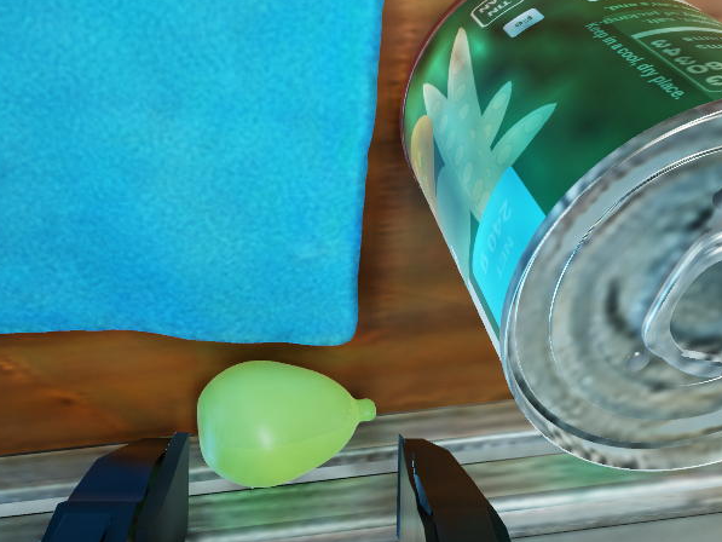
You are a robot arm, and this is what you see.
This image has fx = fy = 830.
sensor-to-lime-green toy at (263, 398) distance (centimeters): 19.7
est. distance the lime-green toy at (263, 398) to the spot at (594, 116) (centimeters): 11.0
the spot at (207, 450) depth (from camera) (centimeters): 19.7
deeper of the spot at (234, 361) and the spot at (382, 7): spot at (234, 361)
